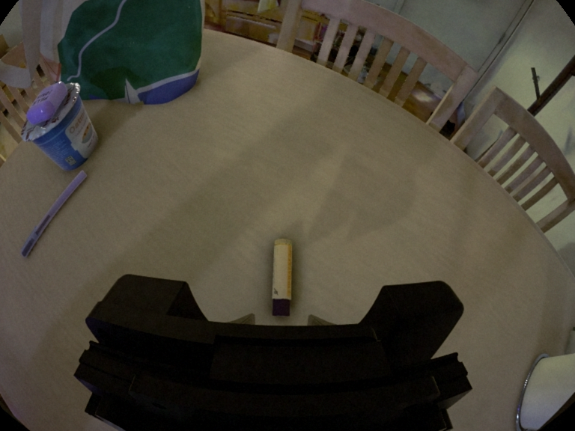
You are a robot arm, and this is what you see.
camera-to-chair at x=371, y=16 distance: 38.5 cm.
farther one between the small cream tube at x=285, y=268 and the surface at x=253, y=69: The surface at x=253, y=69.
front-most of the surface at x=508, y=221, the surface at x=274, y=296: The surface at x=274, y=296.
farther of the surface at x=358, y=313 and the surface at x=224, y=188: The surface at x=224, y=188.
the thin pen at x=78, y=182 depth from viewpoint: 20.9 cm.
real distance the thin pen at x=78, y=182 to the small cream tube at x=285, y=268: 26.9 cm.
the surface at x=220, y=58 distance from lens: 34.4 cm.
